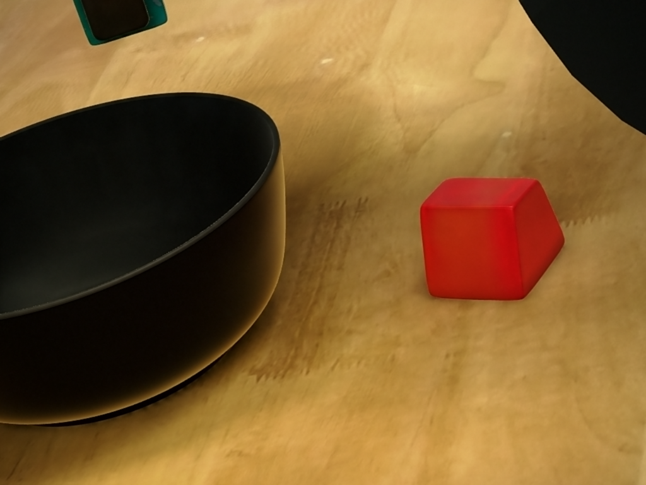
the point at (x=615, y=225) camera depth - 854 millimetres
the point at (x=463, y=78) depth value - 1017 millimetres
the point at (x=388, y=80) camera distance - 1040 millimetres
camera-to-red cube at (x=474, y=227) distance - 827 millimetres
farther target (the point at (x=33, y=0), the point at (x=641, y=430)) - the point at (x=33, y=0)
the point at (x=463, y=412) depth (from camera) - 769 millimetres
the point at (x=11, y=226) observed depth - 929 millimetres
